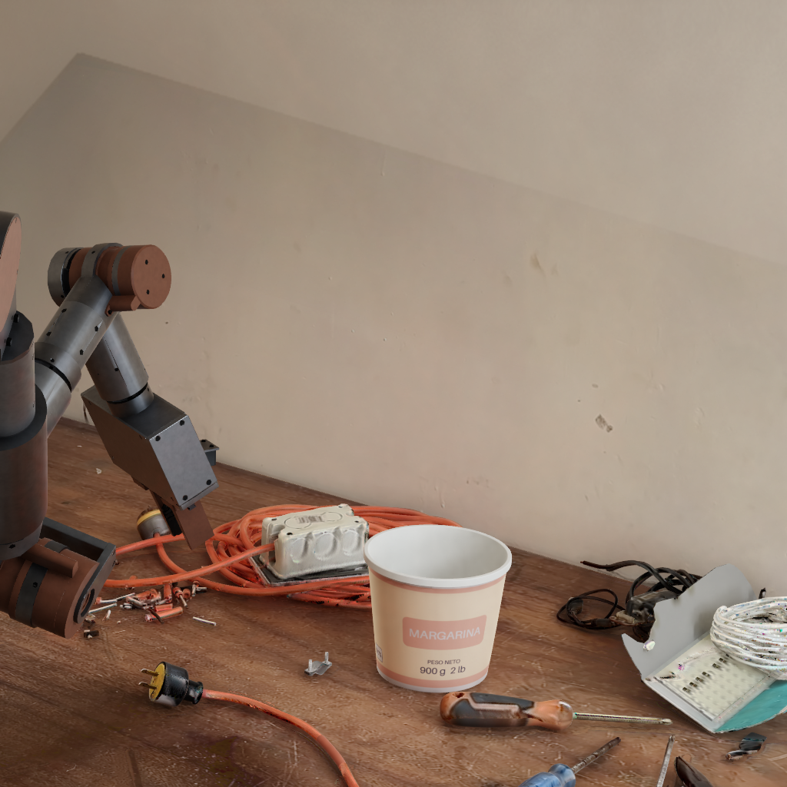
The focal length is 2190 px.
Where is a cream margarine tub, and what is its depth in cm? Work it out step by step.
Position in the image: (459, 574)
Endpoints: (371, 609), (499, 609)
Apparent span = 499 - 371 = 128 px
Physical span ≈ 11.6 cm
Distance = focal length * physical span / apparent span = 2190 * 11.6 / 128 = 198.5 cm
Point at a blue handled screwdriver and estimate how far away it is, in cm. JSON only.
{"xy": [559, 772], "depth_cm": 180.8}
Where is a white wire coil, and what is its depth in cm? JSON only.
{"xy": [750, 612], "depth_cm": 207.5}
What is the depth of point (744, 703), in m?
1.992
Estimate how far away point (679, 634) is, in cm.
203.7
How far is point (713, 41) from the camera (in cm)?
209.5
